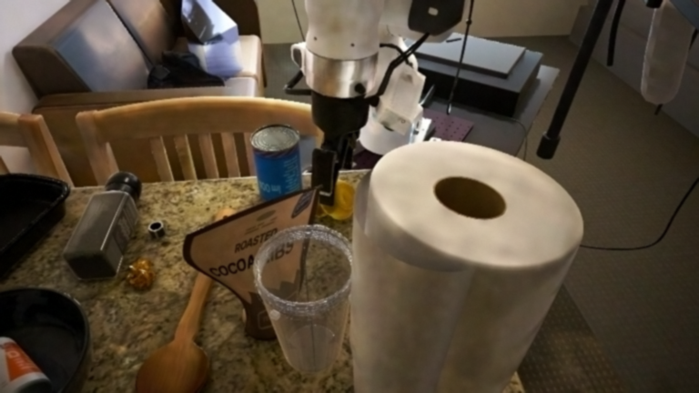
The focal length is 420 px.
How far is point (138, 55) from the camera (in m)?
1.99
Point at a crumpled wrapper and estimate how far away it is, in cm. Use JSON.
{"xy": [143, 268], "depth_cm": 57.1}
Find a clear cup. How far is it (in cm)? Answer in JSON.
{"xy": [301, 296], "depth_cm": 49.8}
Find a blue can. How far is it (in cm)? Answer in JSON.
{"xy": [272, 163], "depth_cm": 62.9}
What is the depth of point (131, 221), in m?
0.63
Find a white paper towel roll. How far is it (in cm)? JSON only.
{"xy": [444, 266], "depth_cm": 25.7}
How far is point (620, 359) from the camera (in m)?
1.53
